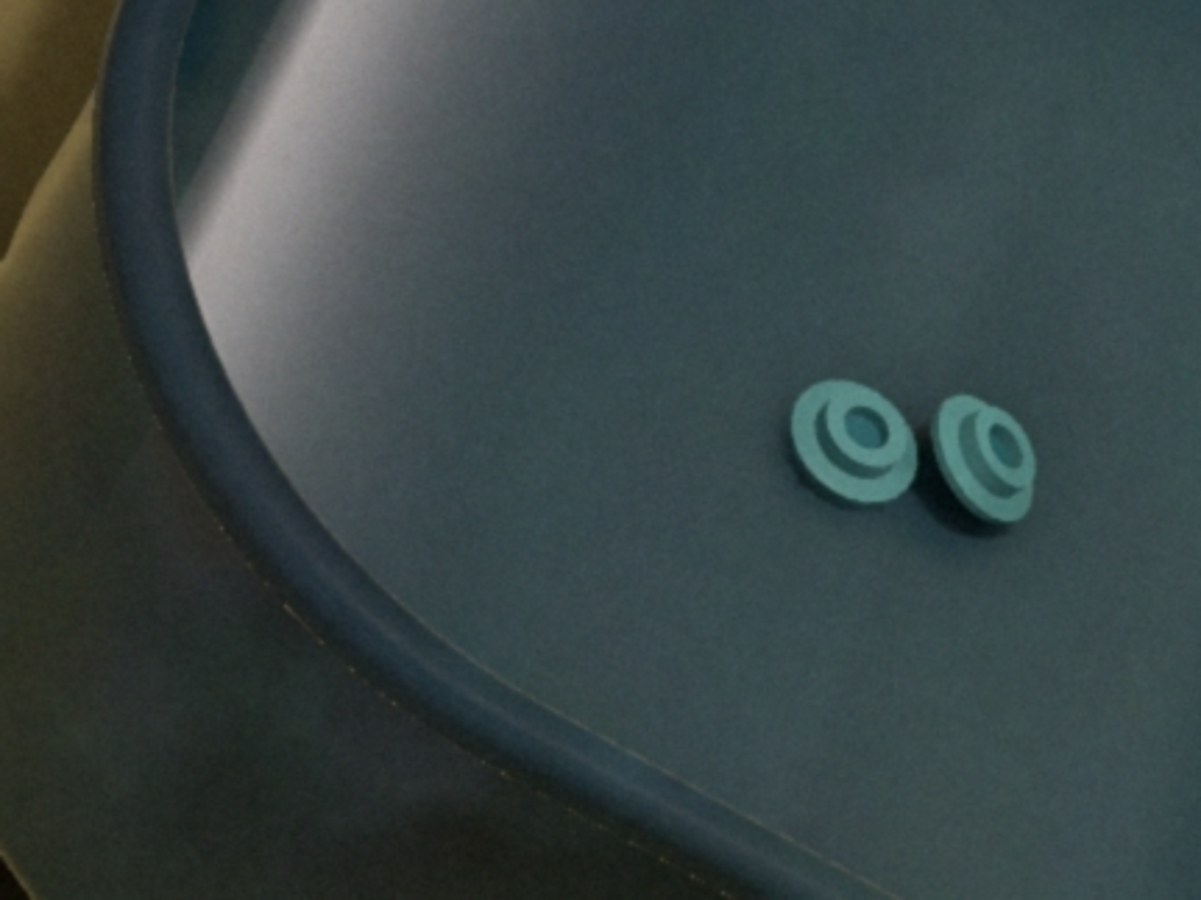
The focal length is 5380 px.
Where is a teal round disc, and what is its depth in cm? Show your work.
Location: (982, 472)
Edge pixels: (955, 395), (1016, 519)
Size in the image = √((1016 − 955)² + (519 − 395)²) = 138 px
Actual size ≈ 1.1 cm
Distance from the camera = focal length × actual size / size in the image = 5380 × 1.1 / 138 = 42.9 cm
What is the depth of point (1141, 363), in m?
0.465
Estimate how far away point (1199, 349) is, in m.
0.469
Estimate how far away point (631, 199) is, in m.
0.449
